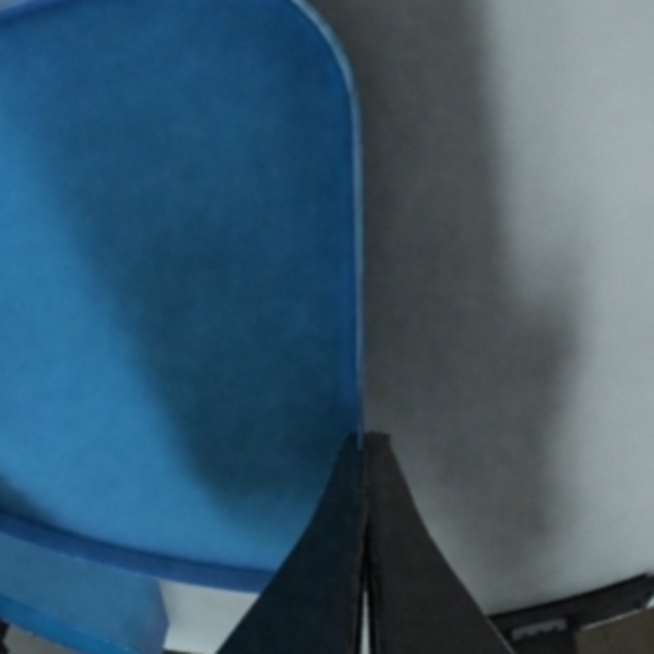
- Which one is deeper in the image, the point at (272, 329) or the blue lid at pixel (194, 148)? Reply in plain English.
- Looks like the point at (272, 329).
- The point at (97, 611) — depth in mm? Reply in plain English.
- The camera is 223 mm from the point at (97, 611).
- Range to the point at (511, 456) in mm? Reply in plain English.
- 158 mm.
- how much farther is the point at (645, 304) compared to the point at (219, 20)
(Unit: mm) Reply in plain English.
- The point at (645, 304) is 61 mm farther back.
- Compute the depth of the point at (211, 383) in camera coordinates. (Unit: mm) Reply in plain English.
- Somewhere near 97 mm.
